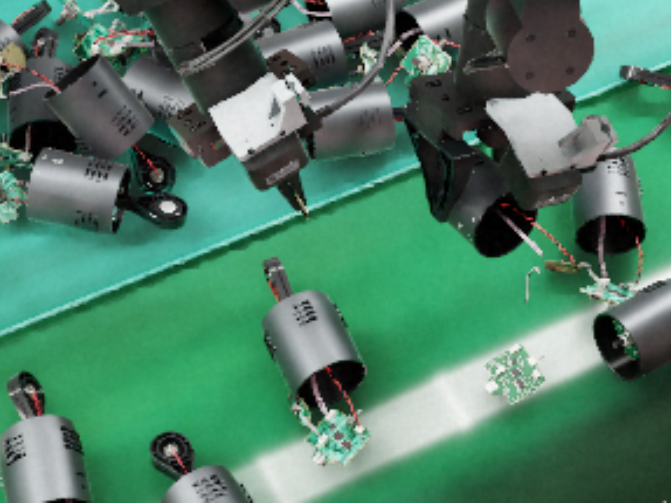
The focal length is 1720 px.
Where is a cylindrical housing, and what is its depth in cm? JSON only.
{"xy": [312, 354], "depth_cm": 120.8}
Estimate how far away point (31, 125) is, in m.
1.339
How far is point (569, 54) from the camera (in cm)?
107.6
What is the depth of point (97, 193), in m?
1.276
